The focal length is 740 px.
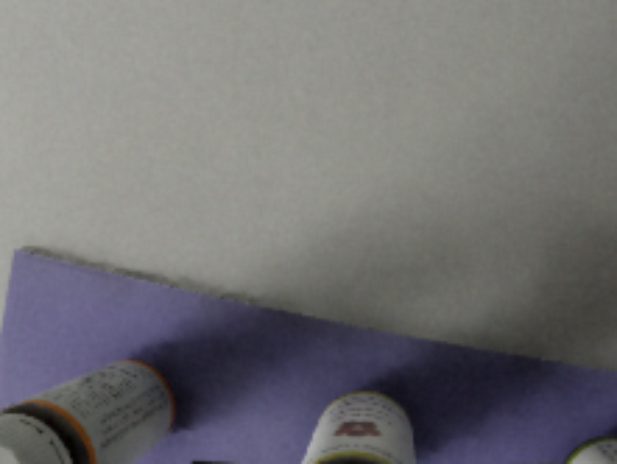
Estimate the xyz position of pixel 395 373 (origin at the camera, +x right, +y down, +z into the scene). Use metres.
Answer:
(0.021, 0.036, 0.183)

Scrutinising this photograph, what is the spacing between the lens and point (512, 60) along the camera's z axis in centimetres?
18.2

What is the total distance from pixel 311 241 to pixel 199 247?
0.029 metres

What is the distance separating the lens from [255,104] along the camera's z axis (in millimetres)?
190

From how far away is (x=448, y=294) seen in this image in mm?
184

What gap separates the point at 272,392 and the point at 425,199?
0.206 ft

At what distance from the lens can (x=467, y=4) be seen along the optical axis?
0.603 feet

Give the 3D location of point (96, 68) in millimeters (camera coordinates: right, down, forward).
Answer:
(-59, -44, 195)

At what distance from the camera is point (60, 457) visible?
0.122 m

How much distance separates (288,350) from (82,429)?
66 millimetres

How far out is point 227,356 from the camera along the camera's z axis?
0.618 ft

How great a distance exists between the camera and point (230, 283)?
190 millimetres

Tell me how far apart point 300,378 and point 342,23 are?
92 millimetres

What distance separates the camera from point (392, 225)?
7.30 inches

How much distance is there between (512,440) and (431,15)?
0.112 m

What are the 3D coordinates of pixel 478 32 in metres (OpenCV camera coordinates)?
(0.044, -0.052, 0.184)

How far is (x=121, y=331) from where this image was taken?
19.2 centimetres
